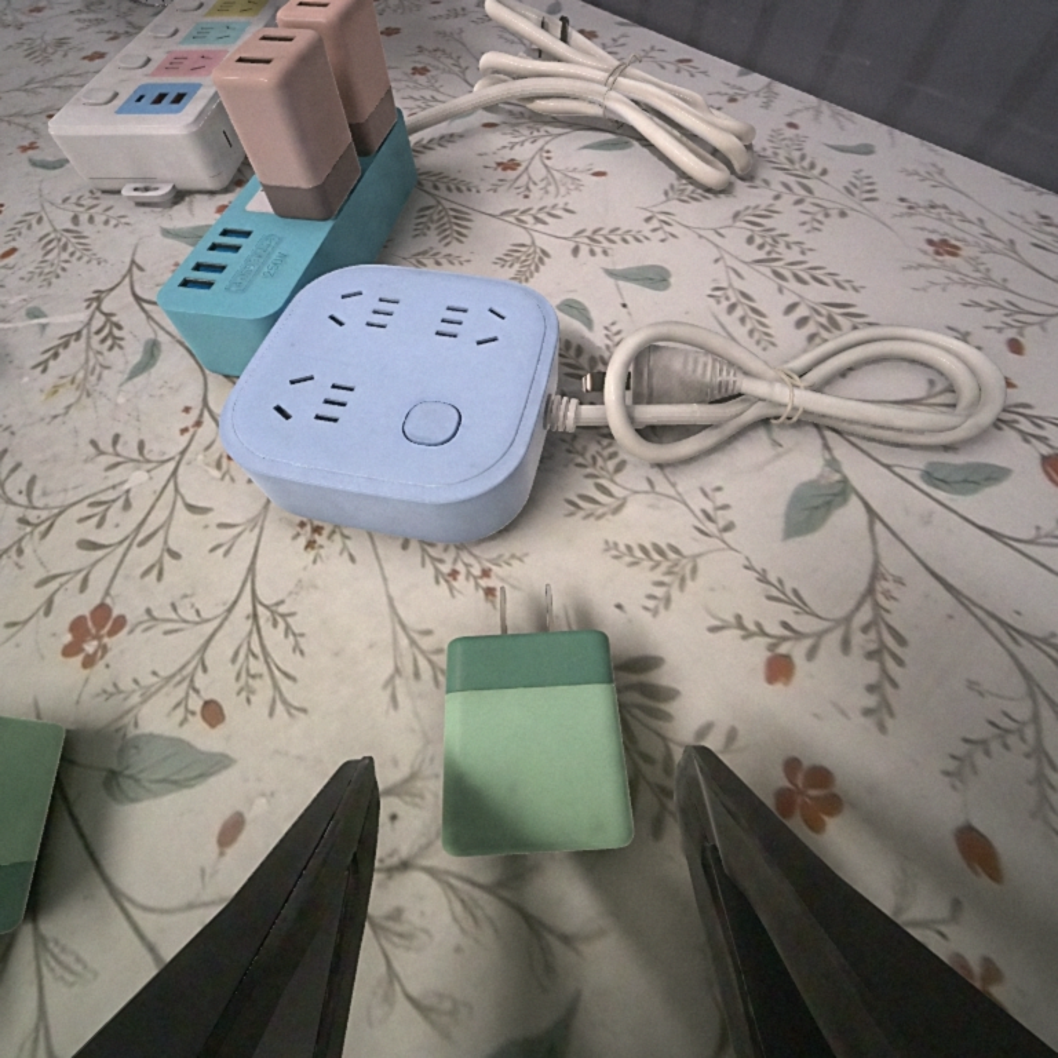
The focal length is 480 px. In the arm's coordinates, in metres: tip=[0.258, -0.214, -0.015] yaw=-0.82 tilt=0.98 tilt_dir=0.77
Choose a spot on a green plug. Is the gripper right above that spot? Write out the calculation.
Green plug: at (539, 732)
Going straight down, the gripper lands at: (526, 780)
Gap right in the picture: about 0.003 m
Gap up in the picture: about 0.009 m
Picture right, in the arm's axes = (cos(yaw), sin(yaw)) = (cos(-0.82), sin(-0.82)) = (0.682, -0.731)
Picture up, in the arm's axes = (-sin(yaw), cos(yaw)) = (0.731, 0.682)
Move = gap right * picture right + gap up * picture up = 0.003 * (0.682, -0.731) + 0.009 * (0.731, 0.682) = (0.009, 0.004) m
Goal = tip + move = (0.258, -0.214) + (0.009, 0.004) = (0.267, -0.210) m
Length of the move = sqrt(0.009^2 + 0.004^2) = 0.010 m
Lined up (within 0.02 m)? 0.010 < 0.02, so yes
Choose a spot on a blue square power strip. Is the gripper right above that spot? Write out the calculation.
Blue square power strip: at (462, 361)
Going straight down, the gripper lands at: (526, 780)
Gap right in the picture: about -0.016 m
Gap up in the picture: about 0.121 m
Picture right, in the arm's axes = (cos(yaw), sin(yaw)) = (cos(-0.82), sin(-0.82)) = (0.682, -0.731)
Picture up, in the arm's axes = (-sin(yaw), cos(yaw)) = (0.731, 0.682)
Move = gap right * picture right + gap up * picture up = -0.016 * (0.682, -0.731) + 0.121 * (0.731, 0.682) = (0.078, 0.094) m
Goal = tip + move = (0.258, -0.214) + (0.078, 0.094) = (0.336, -0.120) m
Length of the move = sqrt(0.078^2 + 0.094^2) = 0.122 m
Lined up (within 0.02 m)? 0.122 >= 0.02, so no
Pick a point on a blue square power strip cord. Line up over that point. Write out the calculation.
Blue square power strip cord: at (688, 411)
Going straight down, the gripper lands at: (526, 780)
Gap right in the picture: about 0.058 m
Gap up in the picture: about 0.106 m
Picture right, in the arm's axes = (cos(yaw), sin(yaw)) = (cos(-0.82), sin(-0.82)) = (0.682, -0.731)
Picture up, in the arm's axes = (-sin(yaw), cos(yaw)) = (0.731, 0.682)
Move = gap right * picture right + gap up * picture up = 0.058 * (0.682, -0.731) + 0.106 * (0.731, 0.682) = (0.117, 0.030) m
Goal = tip + move = (0.258, -0.214) + (0.117, 0.030) = (0.375, -0.184) m
Length of the move = sqrt(0.117^2 + 0.030^2) = 0.121 m
Lined up already (within 0.02 m)? 0.121 >= 0.02, so no
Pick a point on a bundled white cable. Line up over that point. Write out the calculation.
Bundled white cable: at (657, 374)
Going straight down, the gripper lands at: (526, 780)
Gap right in the picture: about 0.050 m
Gap up in the picture: about 0.121 m
Picture right, in the arm's axes = (cos(yaw), sin(yaw)) = (cos(-0.82), sin(-0.82)) = (0.682, -0.731)
Picture up, in the arm's axes = (-sin(yaw), cos(yaw)) = (0.731, 0.682)
Move = gap right * picture right + gap up * picture up = 0.050 * (0.682, -0.731) + 0.121 * (0.731, 0.682) = (0.123, 0.046) m
Goal = tip + move = (0.258, -0.214) + (0.123, 0.046) = (0.381, -0.168) m
Length of the move = sqrt(0.123^2 + 0.046^2) = 0.131 m
Lined up already (within 0.02 m)? 0.131 >= 0.02, so no
